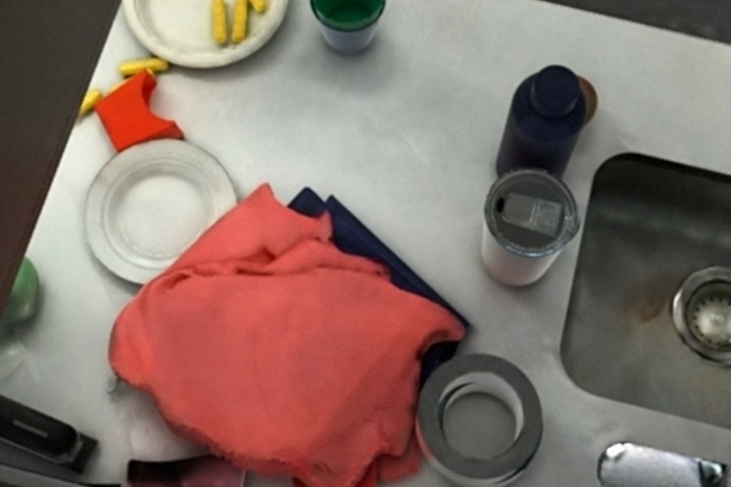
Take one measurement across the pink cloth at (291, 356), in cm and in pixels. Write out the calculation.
Physical span ≈ 23.3 cm
Opposite edges: (225, 458), (357, 256)
Span in the image = √((357 − 225)² + (458 − 256)²) = 241 px
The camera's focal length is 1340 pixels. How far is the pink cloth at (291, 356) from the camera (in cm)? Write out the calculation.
Distance = focal length × physical span / span in the image = 1340 × 23.3 / 241 = 129.6 cm
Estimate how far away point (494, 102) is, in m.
1.452
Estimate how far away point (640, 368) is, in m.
1.492
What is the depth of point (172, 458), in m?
1.286
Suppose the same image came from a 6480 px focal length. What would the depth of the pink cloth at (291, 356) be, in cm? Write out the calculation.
Distance = focal length × physical span / span in the image = 6480 × 23.3 / 241 = 626.5 cm
